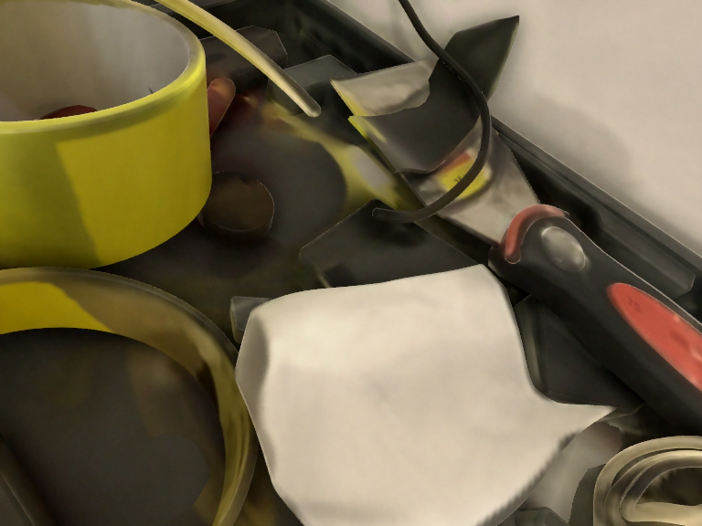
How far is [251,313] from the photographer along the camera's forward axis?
0.389 feet

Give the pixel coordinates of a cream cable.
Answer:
(303, 100)

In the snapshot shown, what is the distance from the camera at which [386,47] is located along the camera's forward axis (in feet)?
0.711

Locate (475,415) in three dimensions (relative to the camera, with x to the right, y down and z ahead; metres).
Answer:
(0.038, 0.046, 0.124)

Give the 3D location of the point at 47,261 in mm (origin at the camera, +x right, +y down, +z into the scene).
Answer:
(-84, 0, 113)

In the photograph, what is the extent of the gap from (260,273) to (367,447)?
77 mm

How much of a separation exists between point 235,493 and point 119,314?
0.064 metres

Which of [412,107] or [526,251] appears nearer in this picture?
[526,251]

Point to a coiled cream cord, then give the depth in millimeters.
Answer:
(610, 497), 119 millimeters

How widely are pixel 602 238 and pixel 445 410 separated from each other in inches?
4.55

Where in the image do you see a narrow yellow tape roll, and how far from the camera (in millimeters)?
(88,291), 115 millimeters

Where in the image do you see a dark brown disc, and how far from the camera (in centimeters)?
(224,215), 15.7 centimeters

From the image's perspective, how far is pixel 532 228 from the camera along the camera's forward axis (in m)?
0.158

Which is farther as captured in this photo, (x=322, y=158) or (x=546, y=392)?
(x=322, y=158)

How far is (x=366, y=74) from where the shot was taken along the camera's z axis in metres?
0.183

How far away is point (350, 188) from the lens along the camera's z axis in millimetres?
195

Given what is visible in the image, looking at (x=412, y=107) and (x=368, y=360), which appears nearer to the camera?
(x=368, y=360)

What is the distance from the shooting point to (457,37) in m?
0.201

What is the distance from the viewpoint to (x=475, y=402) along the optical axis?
5.04 inches

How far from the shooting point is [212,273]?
151mm

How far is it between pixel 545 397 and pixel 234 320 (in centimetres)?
10.3

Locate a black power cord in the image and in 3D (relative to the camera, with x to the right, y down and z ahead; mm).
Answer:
(484,141), at (55, -50, 170)

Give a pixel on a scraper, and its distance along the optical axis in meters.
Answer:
[540, 247], 0.154 meters
